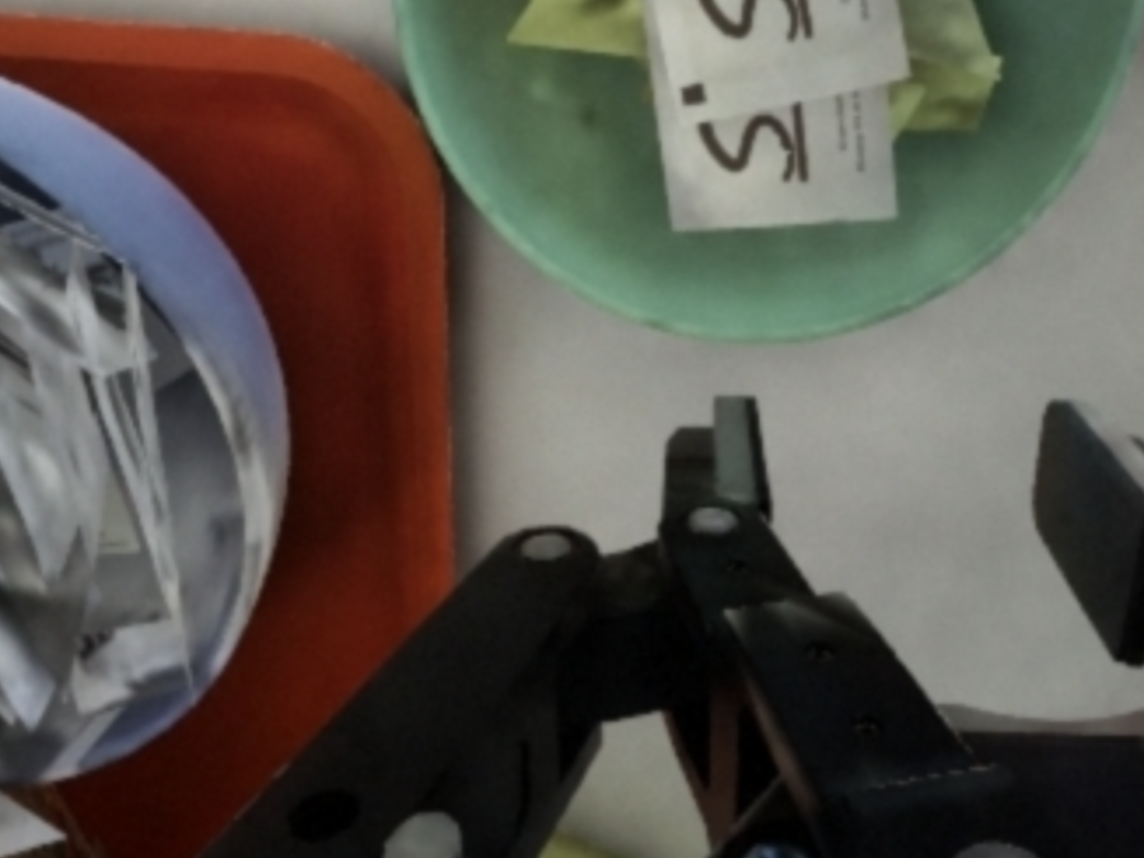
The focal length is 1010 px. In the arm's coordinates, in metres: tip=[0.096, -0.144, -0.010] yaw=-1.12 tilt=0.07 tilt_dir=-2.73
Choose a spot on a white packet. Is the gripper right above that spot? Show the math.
White packet: at (785, 176)
Spot straight below the gripper: (821, 275)
Offset right in the picture ≈ -0.014 m
Offset up in the picture ≈ 0.035 m
Picture right, in the arm's axes = (cos(yaw), sin(yaw)) = (cos(-1.12), sin(-1.12)) = (0.436, -0.900)
Picture up, in the arm's axes = (-sin(yaw), cos(yaw)) = (0.900, 0.436)
Move = offset right × picture right + offset up × picture up = -0.014 × (0.436, -0.900) + 0.035 × (0.900, 0.436) = (0.025, 0.028) m
Goal = tip + move = (0.096, -0.144) + (0.025, 0.028) = (0.121, -0.116) m
Distance to move = √(0.025² + 0.028²) = 0.038 m
Lined up (within 0.02 m)? 0.038 ≥ 0.02, so no
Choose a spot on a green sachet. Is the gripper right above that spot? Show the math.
Green sachet: at (949, 19)
Spot straight below the gripper: (821, 275)
Offset right in the picture ≈ 0.013 m
Offset up in the picture ≈ 0.061 m
Picture right, in the arm's axes = (cos(yaw), sin(yaw)) = (cos(-1.12), sin(-1.12)) = (0.436, -0.900)
Picture up, in the arm's axes = (-sin(yaw), cos(yaw)) = (0.900, 0.436)
Move = offset right × picture right + offset up × picture up = 0.013 × (0.436, -0.900) + 0.061 × (0.900, 0.436) = (0.061, 0.015) m
Goal = tip + move = (0.096, -0.144) + (0.061, 0.015) = (0.157, -0.129) m
Distance to move = √(0.061² + 0.015²) = 0.063 m
Lined up (within 0.02 m)? 0.063 ≥ 0.02, so no
